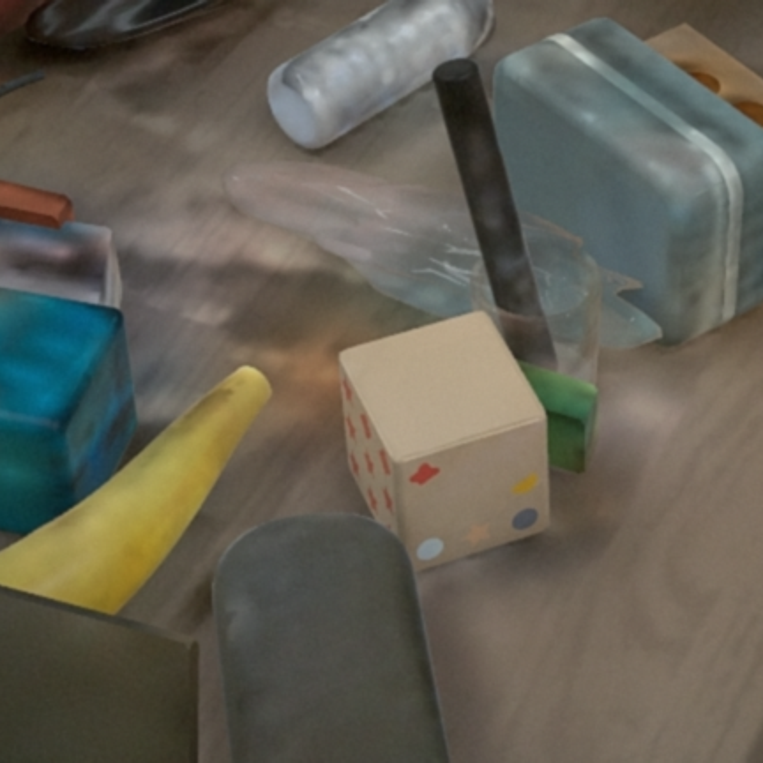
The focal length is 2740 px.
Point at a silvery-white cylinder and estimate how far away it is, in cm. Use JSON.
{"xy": [405, 45], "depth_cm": 103.8}
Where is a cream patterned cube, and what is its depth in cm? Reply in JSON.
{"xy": [440, 403], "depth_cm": 85.7}
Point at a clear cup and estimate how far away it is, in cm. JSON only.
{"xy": [516, 262], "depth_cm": 90.8}
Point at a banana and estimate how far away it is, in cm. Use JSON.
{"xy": [126, 525], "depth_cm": 84.5}
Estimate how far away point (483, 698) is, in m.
0.84
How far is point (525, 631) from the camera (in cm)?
86.0
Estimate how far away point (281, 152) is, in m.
1.04
